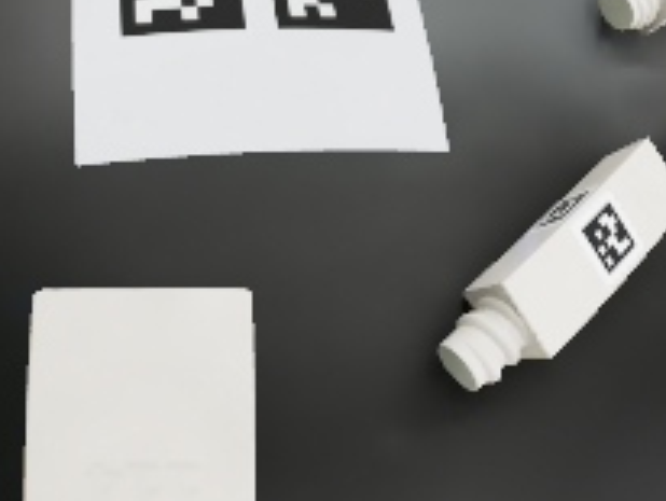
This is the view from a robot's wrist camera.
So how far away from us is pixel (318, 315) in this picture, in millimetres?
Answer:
Pixel (318, 315) sits about 211 millimetres away.
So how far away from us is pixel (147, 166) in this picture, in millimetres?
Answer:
Pixel (147, 166) sits about 207 millimetres away.
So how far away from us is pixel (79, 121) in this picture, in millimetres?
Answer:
Pixel (79, 121) sits about 204 millimetres away.
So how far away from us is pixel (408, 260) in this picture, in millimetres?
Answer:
Pixel (408, 260) sits about 223 millimetres away.
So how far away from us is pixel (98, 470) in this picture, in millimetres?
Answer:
Pixel (98, 470) sits about 69 millimetres away.
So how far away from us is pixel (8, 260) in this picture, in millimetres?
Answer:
Pixel (8, 260) sits about 189 millimetres away.
